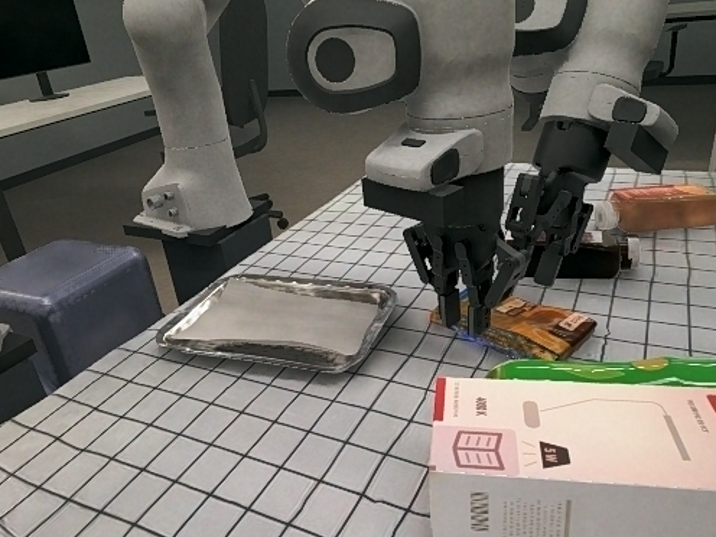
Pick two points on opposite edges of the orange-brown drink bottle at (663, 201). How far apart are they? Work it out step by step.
Physical span: about 6.3 cm
Edges: (662, 186), (665, 229)
Apparent span = sqrt((665 - 662)^2 + (229 - 186)^2) = 43 px
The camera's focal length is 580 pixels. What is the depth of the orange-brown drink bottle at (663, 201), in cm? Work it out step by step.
Distance = focal length * physical span / apparent span = 580 * 6.3 / 43 = 85.0 cm
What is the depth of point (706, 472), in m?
0.335
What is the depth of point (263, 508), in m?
0.453
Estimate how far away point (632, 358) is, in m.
0.573
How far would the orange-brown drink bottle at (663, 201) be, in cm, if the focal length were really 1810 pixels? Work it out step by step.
Distance = focal length * physical span / apparent span = 1810 * 6.3 / 43 = 265.2 cm
